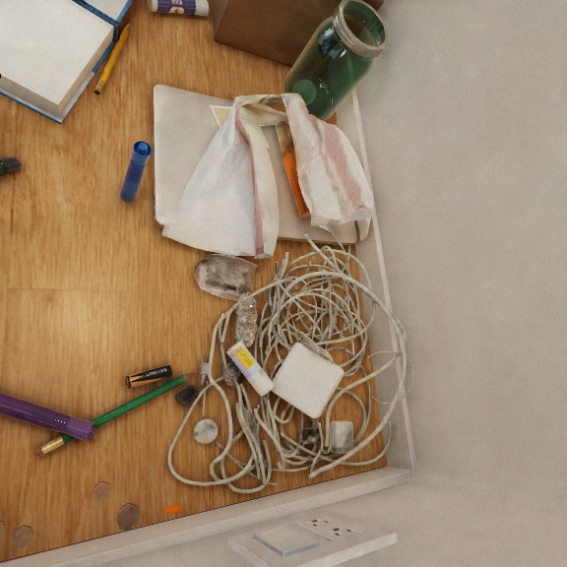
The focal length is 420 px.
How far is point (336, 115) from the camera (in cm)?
74.9
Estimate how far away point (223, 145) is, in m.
0.57
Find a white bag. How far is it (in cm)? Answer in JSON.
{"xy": [251, 230], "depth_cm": 56.1}
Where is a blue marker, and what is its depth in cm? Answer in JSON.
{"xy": [131, 174], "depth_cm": 47.0}
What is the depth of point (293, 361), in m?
0.53
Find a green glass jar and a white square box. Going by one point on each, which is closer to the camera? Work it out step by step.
Green glass jar: pixel (319, 61), depth ~ 61.2 cm
White square box: pixel (303, 389), depth ~ 51.8 cm
Compare the depths: 51.8 < 61.2
Closer to the camera: white square box
